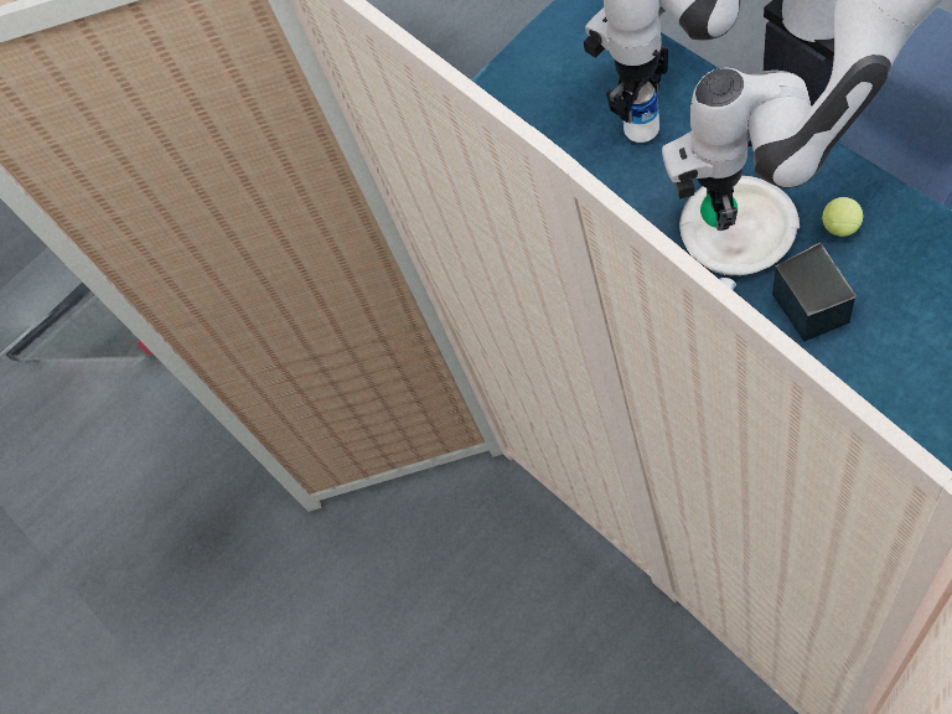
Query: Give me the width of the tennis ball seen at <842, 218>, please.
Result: 0.2 ft.
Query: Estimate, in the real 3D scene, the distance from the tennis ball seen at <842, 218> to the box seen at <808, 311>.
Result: 0.7 ft.
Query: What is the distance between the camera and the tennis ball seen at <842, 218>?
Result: 6.7 ft.
